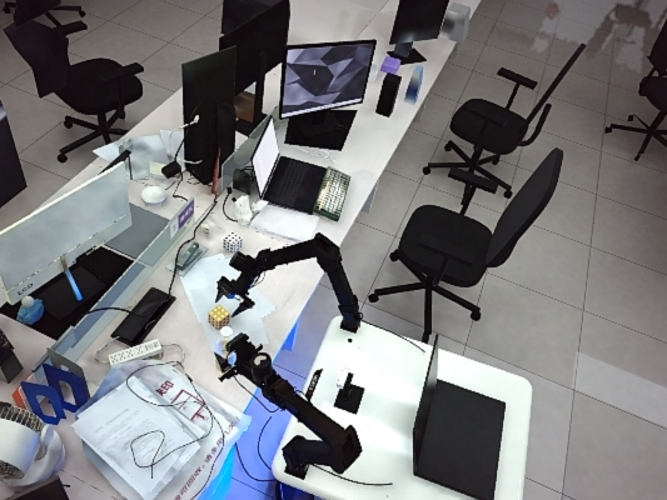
Need depth of the surface at <218, 89> from the camera. Report lengths in m. Roughly is fine. 2.5 m.
Between the white paper sheet at <198, 274> and the laptop at <464, 441>, which is nearer the lens? The laptop.
distance from the white paper sheet at <198, 274> to the laptop at <464, 441>? Report lengths in m. Roughly is fine. 1.2 m.
At what distance from the camera does the desk fan at <30, 460> appear? Report lengths in m. Roughly is fine. 1.6 m.
